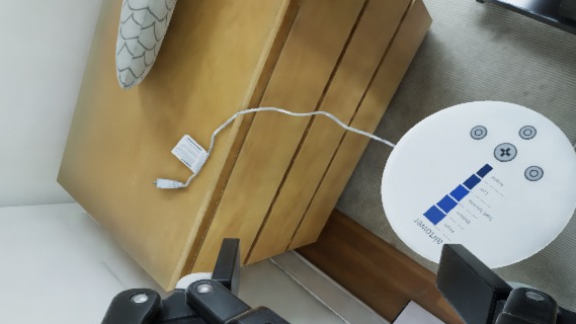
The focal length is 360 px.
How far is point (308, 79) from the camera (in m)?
0.74
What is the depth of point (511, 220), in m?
0.24
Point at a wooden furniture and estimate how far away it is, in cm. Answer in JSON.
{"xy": [377, 102], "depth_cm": 107.5}
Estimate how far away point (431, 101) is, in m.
1.15
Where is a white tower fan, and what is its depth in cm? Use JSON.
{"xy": [511, 171], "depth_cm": 25.2}
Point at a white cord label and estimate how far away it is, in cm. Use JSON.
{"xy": [197, 156], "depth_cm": 67.1}
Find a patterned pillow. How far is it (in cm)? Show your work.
Location: (139, 20)
Endpoints: (117, 38), (160, 45)
Size in pixels = √((160 - 117)² + (45 - 38)²) = 44 px
Actual size ≈ 7.3 cm
Distance from the camera = focal length × actual size / size in pixels = 360 × 7.3 / 44 = 59.7 cm
